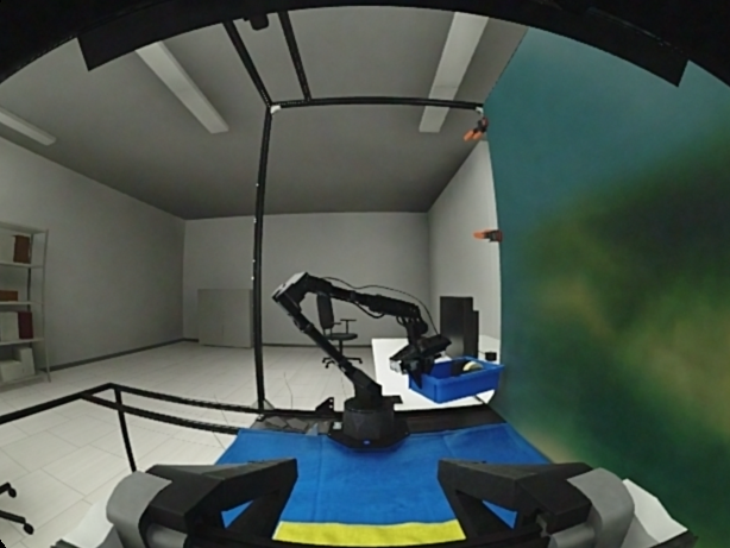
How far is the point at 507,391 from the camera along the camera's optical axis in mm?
788

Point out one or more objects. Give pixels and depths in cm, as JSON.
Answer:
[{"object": "blue bin", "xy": [454, 390], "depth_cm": 75.6}]

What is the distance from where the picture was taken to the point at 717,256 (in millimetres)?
195

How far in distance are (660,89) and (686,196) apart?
0.155m

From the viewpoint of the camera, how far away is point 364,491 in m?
0.490

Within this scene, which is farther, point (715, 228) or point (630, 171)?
point (630, 171)

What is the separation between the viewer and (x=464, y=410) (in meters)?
0.870

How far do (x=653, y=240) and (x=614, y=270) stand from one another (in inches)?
3.91

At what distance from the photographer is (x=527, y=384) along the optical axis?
68.5 cm

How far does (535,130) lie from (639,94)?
34.3cm

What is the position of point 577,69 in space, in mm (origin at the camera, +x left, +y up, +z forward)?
(-400, 386, 408)

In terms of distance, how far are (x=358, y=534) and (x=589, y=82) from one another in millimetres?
838

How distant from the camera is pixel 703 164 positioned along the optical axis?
0.200 metres

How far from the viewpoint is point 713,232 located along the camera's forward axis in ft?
0.651

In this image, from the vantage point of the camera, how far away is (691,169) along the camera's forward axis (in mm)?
221

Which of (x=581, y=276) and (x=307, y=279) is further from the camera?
(x=307, y=279)

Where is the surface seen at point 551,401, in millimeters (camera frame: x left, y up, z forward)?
(-405, -279, 564)
